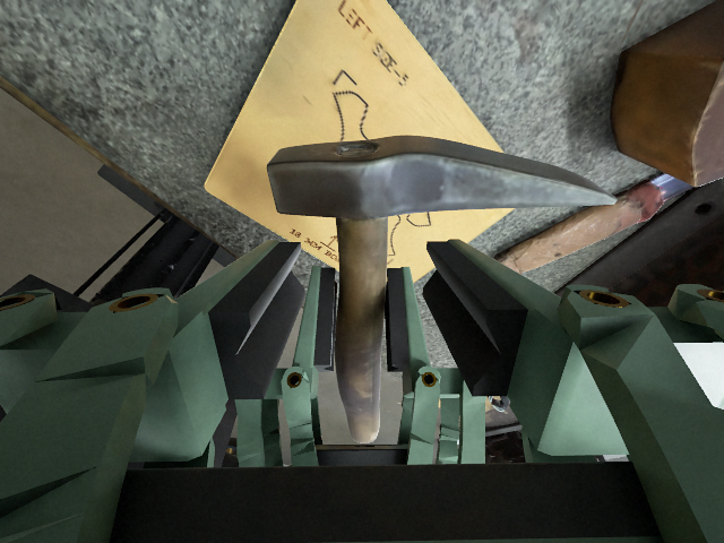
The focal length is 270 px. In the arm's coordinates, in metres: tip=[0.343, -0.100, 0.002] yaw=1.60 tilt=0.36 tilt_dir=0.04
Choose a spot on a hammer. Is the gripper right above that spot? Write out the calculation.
Hammer: at (320, 189)
Where the gripper would land: (362, 236)
Gap right in the picture ≈ -0.016 m
Gap up in the picture ≈ 0.022 m
Picture right, in the arm's axes = (cos(yaw), sin(yaw)) = (cos(1.60), sin(1.60)) = (-0.029, 1.000)
Picture up, in the arm's axes = (-sin(yaw), cos(yaw)) = (-1.000, -0.029)
Move = gap right × picture right + gap up × picture up = -0.016 × (-0.029, 1.000) + 0.022 × (-1.000, -0.029) = (-0.022, -0.017) m
Goal = tip + move = (0.343, -0.100) + (-0.022, -0.017) = (0.321, -0.117) m
Distance to move = √((-0.022)² + (-0.017)²) = 0.028 m
Lined up (within 0.02 m)? 0.028 ≥ 0.02, so no
